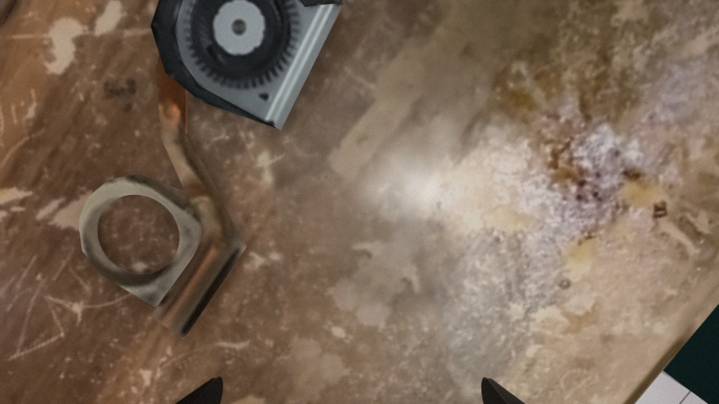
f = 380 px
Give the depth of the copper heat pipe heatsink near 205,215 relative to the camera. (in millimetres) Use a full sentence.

From where the picture was taken, the copper heat pipe heatsink near 205,215 is about 146mm away.

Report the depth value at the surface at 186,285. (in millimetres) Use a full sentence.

The surface at 186,285 appears at a camera distance of 150mm.

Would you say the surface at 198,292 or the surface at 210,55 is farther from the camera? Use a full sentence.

Between the surface at 198,292 and the surface at 210,55, the greater distance from the camera belongs to the surface at 198,292.

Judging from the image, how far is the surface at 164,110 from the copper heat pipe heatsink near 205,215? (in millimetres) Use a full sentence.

The real-world distance between the surface at 164,110 and the copper heat pipe heatsink near 205,215 is approximately 42mm.

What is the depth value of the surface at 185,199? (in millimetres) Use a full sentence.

From the look of it, the surface at 185,199 is 147mm from the camera.

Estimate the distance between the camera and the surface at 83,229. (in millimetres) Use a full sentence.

The distance from the camera to the surface at 83,229 comes out to 148mm.

